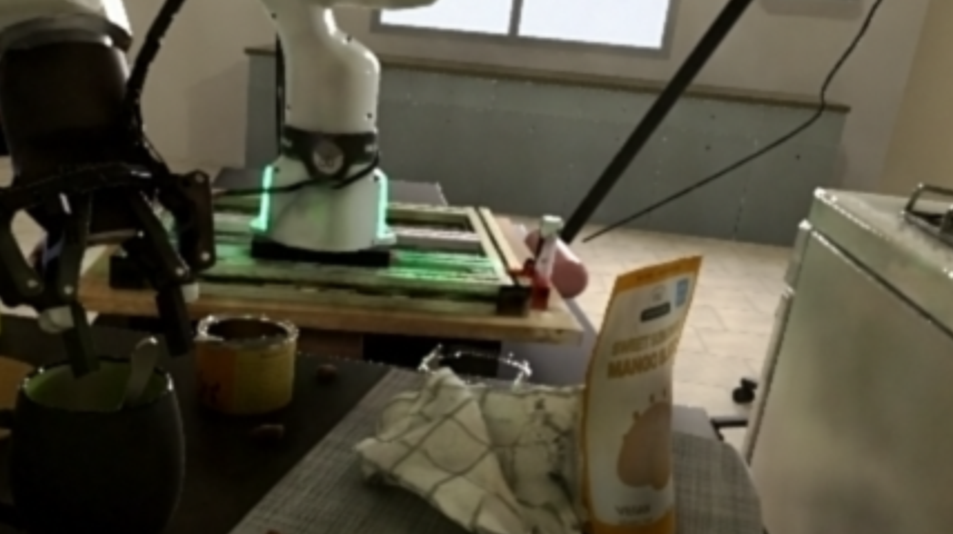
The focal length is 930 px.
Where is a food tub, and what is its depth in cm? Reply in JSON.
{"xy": [261, 372], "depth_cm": 76.6}
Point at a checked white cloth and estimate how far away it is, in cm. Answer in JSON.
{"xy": [497, 483], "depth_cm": 61.6}
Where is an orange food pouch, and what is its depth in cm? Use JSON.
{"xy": [642, 410], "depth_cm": 61.0}
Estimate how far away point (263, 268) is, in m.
1.11
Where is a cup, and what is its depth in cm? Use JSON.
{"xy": [119, 508], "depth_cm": 53.0}
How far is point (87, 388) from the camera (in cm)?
60.1
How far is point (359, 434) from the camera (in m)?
0.76
